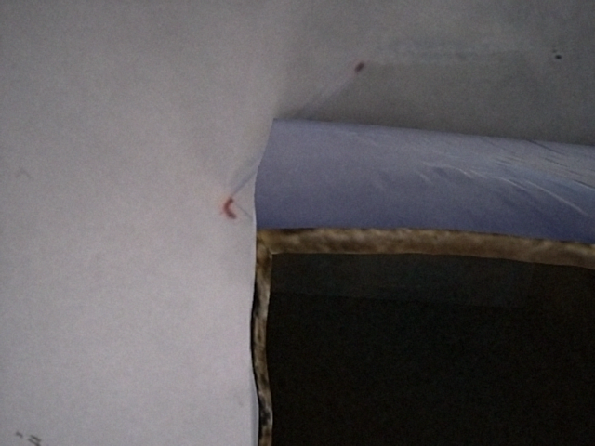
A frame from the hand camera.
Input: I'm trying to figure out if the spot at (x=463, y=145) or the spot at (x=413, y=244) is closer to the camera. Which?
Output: the spot at (x=413, y=244)
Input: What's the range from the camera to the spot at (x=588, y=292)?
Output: roughly 22.6 cm
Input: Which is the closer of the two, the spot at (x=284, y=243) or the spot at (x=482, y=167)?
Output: the spot at (x=284, y=243)
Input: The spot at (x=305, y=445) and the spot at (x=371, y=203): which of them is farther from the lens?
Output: the spot at (x=305, y=445)
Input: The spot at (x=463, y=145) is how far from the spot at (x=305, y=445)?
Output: roughly 13.5 cm
